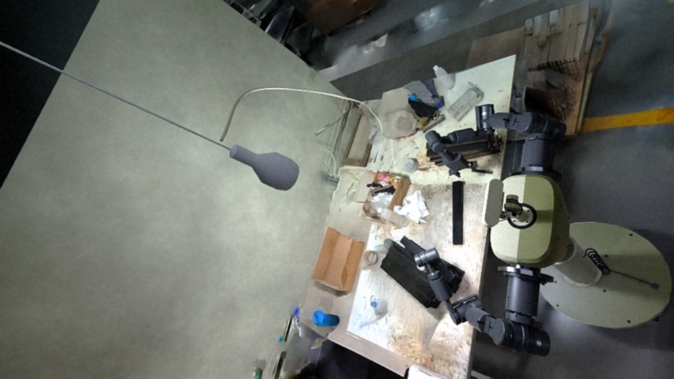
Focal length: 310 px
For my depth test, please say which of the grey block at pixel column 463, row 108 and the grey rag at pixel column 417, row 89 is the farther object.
the grey rag
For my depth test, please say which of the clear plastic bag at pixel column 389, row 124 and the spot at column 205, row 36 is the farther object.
the clear plastic bag at pixel column 389, row 124
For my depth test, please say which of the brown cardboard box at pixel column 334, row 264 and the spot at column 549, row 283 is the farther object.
the brown cardboard box at pixel column 334, row 264
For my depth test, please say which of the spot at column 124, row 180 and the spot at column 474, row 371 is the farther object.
the spot at column 474, row 371
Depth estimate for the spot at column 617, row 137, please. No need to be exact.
7 feet
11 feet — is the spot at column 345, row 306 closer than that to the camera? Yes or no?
yes
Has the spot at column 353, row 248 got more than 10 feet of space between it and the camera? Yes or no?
no
